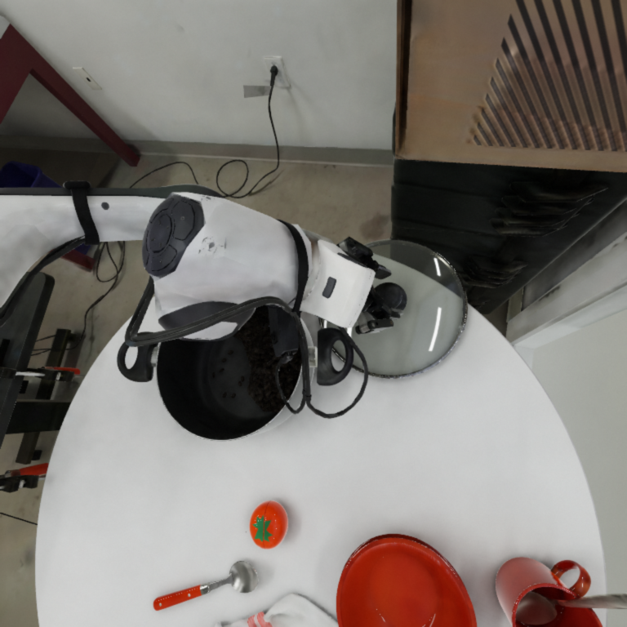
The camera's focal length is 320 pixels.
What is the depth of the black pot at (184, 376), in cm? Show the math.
Real size ≈ 17.6 cm
Opposite edges: (172, 417), (241, 341)
Size in the image = √((241 − 172)² + (417 − 341)²) = 103 px
Depth = focal length × real size / size in the image = 320 × 17.6 / 103 = 54.7 cm
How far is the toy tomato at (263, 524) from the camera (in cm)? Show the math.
Real size ≈ 5.7 cm
Opposite edges: (249, 524), (288, 524)
Size in the image = 288 − 249 = 39 px
Depth = focal length × real size / size in the image = 320 × 5.7 / 39 = 46.8 cm
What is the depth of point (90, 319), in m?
1.656
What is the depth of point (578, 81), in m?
0.265
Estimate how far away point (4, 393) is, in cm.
58.1
